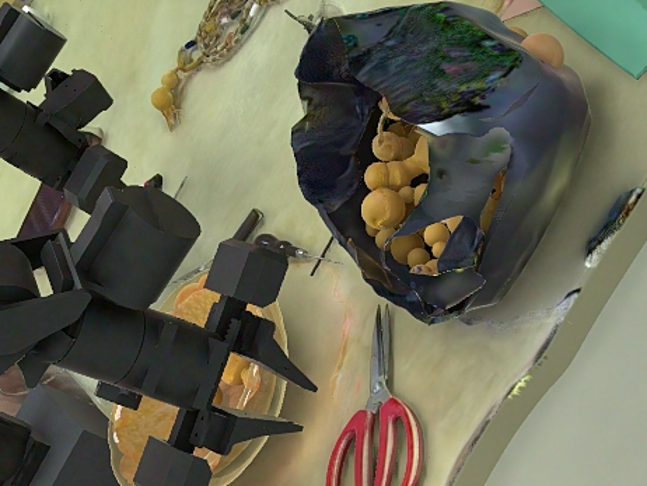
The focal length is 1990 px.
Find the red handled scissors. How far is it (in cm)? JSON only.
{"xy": [387, 467], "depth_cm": 159.5}
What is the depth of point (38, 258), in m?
1.310
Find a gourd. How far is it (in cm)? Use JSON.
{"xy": [383, 202], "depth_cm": 163.5}
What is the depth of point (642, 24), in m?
1.557
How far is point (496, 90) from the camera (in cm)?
150.6
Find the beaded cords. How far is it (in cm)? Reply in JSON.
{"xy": [165, 105], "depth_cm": 208.7}
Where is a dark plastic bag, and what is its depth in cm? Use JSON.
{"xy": [513, 95], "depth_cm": 150.8}
